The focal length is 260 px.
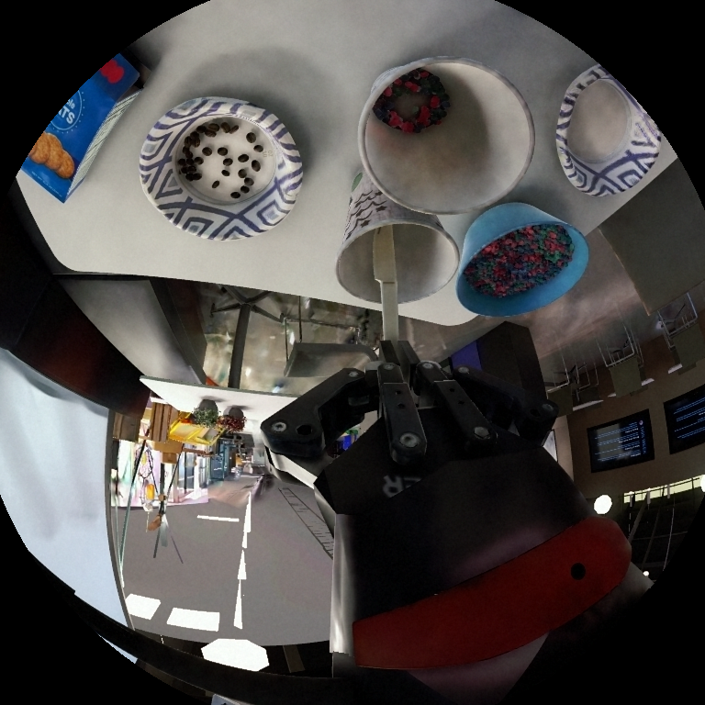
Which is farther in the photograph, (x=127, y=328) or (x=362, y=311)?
(x=362, y=311)

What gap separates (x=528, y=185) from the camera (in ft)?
0.638

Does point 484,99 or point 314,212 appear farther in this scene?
point 314,212

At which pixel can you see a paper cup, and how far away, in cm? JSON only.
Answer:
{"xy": [445, 155], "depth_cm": 13.7}

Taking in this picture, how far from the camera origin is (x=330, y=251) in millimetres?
305

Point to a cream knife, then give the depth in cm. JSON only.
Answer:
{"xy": [391, 308], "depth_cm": 17.9}

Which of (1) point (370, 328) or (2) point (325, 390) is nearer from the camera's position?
(2) point (325, 390)

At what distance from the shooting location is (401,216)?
139mm

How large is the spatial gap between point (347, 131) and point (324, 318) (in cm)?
176.8

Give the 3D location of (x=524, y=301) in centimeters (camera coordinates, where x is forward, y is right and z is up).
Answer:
(30.9, 24.3, 7.2)

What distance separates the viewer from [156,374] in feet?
4.921

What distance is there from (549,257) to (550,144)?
13.7cm

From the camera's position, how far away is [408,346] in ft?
0.527

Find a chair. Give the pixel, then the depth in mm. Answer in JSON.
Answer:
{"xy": [333, 357], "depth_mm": 1434}

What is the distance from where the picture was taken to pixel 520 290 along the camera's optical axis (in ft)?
1.008

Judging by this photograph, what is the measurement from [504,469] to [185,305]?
62.29 inches

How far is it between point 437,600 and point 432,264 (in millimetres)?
212

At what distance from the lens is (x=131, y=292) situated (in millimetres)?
688

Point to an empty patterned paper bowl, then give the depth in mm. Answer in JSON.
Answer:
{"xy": [570, 153], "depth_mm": 136}

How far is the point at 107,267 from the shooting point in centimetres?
26.3

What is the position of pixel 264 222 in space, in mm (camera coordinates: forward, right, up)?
(217, -83, 122)
